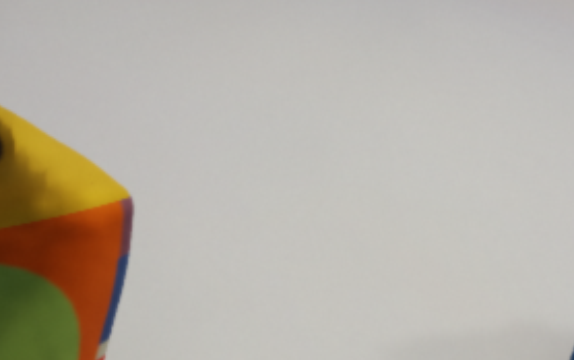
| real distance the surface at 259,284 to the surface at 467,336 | 56 millimetres |
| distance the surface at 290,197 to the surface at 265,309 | 71 millimetres |
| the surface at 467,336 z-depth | 385 millimetres |
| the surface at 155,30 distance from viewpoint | 549 millimetres |
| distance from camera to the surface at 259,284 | 386 millimetres |
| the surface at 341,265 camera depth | 406 millimetres |
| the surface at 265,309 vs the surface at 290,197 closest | the surface at 265,309 |
